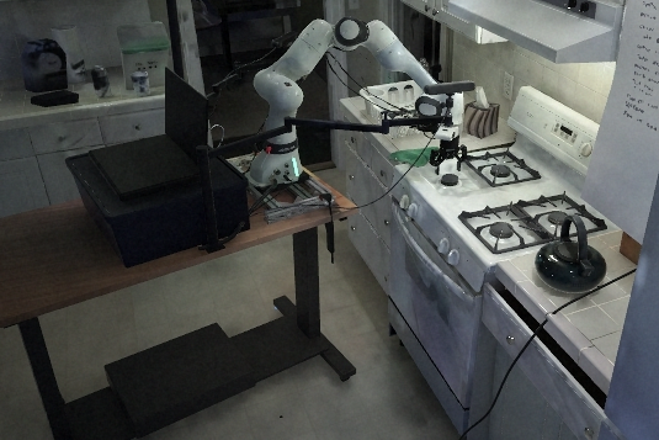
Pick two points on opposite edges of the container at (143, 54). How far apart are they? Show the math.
Physical size ≈ 22.3 cm
Opposite edges: (122, 57), (168, 52)
Size in pixels = √((168 − 122)² + (57 − 52)²) = 46 px
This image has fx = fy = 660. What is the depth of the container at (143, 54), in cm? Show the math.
Distance = focal length × physical size ÷ size in pixels = 660 × 22.3 ÷ 46 = 320.0 cm
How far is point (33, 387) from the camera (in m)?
2.85
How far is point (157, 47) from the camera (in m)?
3.31
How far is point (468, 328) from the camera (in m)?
2.21
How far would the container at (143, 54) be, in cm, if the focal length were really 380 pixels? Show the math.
Distance = focal length × physical size ÷ size in pixels = 380 × 22.3 ÷ 46 = 184.2 cm
